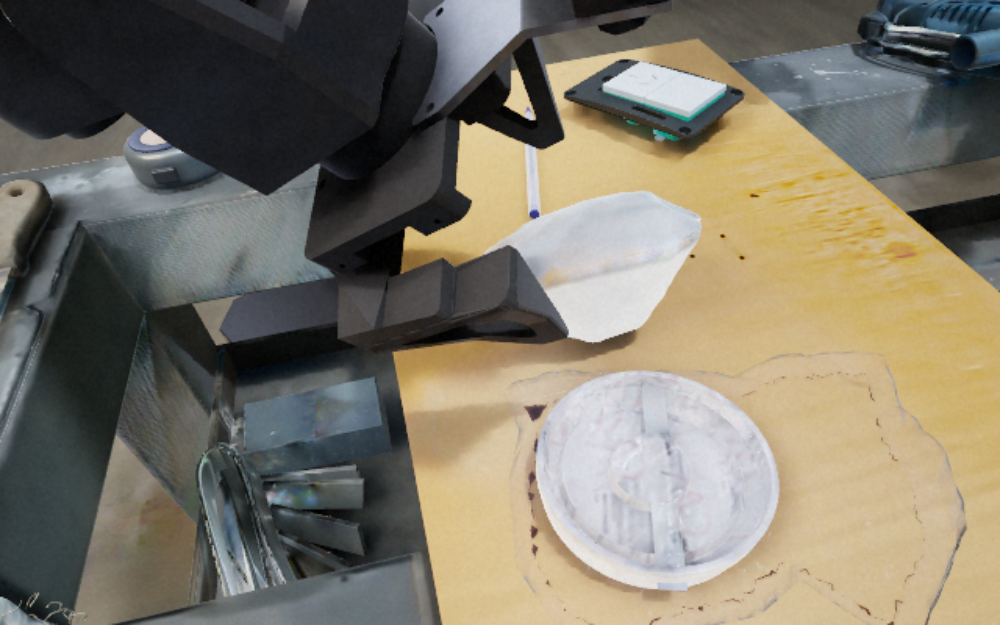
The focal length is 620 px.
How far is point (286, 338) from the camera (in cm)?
72.1
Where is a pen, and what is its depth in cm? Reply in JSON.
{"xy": [530, 158], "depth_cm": 45.4}
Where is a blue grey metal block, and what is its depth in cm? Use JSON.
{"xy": [275, 449], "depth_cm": 60.9}
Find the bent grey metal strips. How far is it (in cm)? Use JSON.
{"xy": [207, 475], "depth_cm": 57.7}
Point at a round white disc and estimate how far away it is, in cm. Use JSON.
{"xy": [677, 461], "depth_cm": 26.9}
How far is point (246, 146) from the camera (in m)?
0.175
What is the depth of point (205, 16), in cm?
13.8
